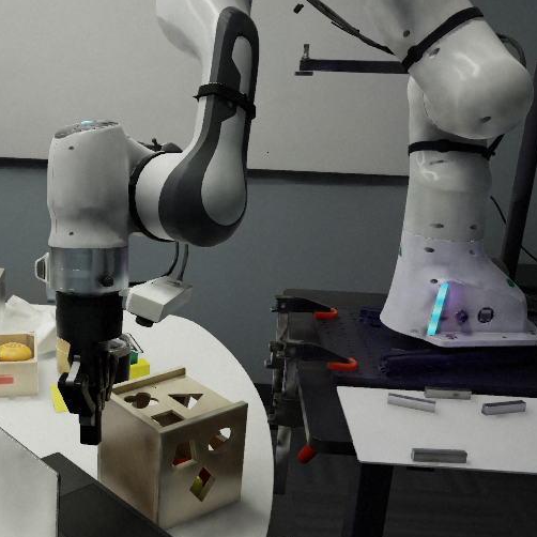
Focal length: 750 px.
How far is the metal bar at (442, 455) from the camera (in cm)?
81.8
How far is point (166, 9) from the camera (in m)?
0.843
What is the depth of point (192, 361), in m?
1.430
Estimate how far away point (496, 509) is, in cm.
222.1
